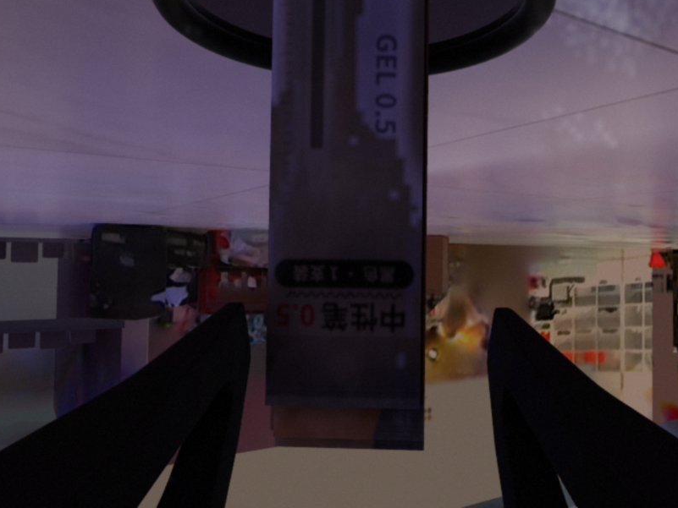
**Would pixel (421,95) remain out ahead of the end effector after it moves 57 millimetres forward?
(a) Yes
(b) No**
b

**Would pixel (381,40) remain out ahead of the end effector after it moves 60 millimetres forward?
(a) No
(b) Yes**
a

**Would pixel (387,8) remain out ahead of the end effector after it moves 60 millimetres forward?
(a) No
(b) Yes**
a

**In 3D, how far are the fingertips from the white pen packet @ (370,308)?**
6 millimetres

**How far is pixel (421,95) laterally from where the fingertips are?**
right: 10 millimetres

